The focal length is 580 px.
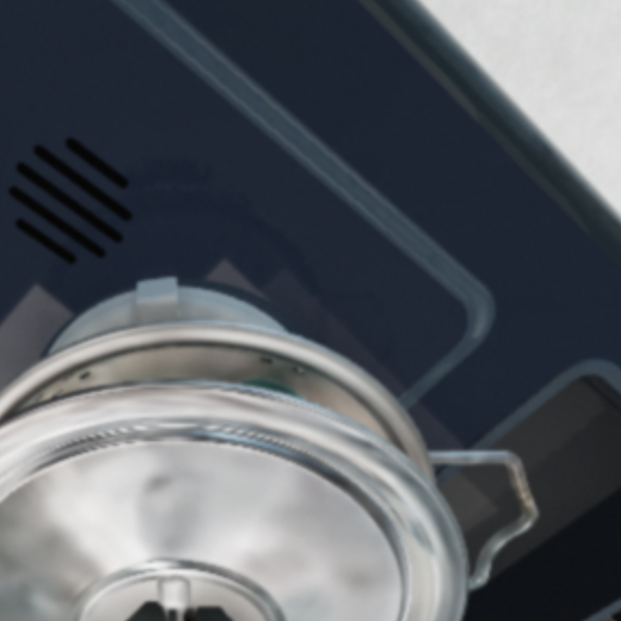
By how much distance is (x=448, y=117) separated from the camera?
14.4cm

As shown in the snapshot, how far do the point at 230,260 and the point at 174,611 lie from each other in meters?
0.082

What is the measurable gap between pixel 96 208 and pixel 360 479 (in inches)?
3.35

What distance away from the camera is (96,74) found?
0.121 m

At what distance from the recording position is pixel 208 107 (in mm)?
129

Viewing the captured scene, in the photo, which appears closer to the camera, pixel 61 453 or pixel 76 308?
pixel 61 453

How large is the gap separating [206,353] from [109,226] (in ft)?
0.130

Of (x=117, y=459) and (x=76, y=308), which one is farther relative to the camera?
(x=76, y=308)

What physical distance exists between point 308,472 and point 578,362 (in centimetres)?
11.4

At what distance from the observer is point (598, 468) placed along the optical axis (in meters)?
0.242

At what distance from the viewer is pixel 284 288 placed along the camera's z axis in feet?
0.488

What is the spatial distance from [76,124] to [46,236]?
0.026 meters

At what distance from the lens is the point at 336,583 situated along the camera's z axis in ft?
0.315

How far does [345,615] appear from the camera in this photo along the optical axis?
0.100 meters

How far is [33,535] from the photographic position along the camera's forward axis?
8.1cm

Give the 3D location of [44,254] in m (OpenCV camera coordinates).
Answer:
(-0.064, -0.014, 0.131)

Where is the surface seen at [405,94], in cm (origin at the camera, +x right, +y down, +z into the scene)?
(1.7, -4.5, 14.0)

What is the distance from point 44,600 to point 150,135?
0.317 ft

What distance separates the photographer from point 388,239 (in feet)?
0.491

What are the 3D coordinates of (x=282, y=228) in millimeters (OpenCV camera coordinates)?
(-9, -19, 143)
